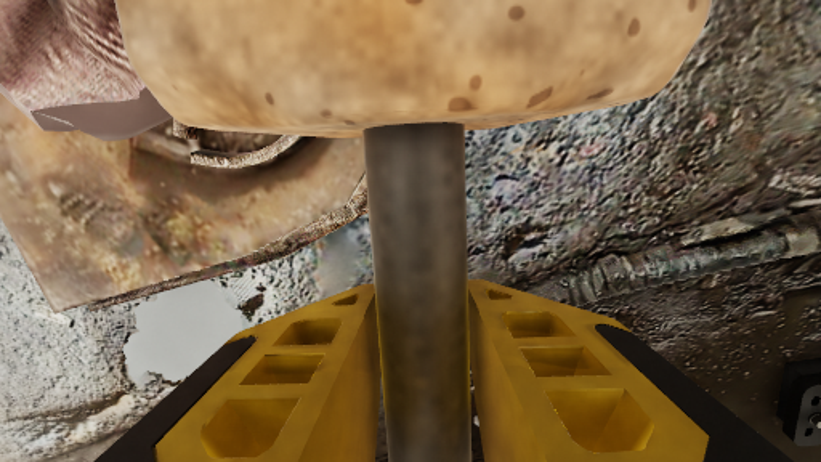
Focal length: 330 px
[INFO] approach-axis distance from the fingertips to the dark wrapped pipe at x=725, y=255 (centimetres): 11.9
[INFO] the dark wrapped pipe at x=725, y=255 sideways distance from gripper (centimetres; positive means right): 21.7
